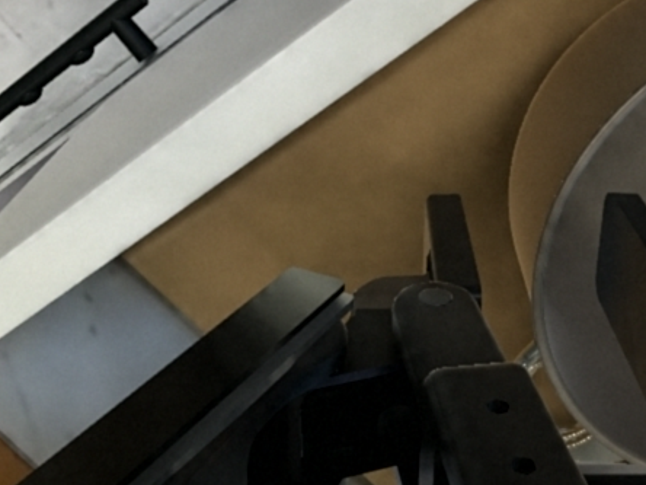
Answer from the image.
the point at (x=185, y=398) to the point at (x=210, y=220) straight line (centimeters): 14.2
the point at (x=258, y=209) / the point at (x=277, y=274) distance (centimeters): 2.1
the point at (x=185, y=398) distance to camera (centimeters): 10.1
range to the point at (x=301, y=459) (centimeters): 12.1
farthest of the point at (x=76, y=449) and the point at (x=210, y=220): point at (x=210, y=220)
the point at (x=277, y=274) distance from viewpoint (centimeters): 24.9
